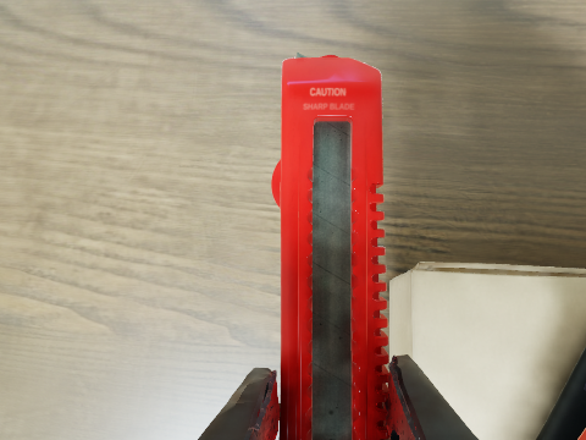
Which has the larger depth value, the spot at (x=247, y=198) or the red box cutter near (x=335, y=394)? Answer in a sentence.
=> Looking at the spot at (x=247, y=198) and the red box cutter near (x=335, y=394), the one further back is the spot at (x=247, y=198).
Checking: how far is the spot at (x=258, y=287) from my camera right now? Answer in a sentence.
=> From where the picture was taken, the spot at (x=258, y=287) is about 262 mm away.
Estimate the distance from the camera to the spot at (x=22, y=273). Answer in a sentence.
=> Measured from the camera, the spot at (x=22, y=273) is 286 mm away.
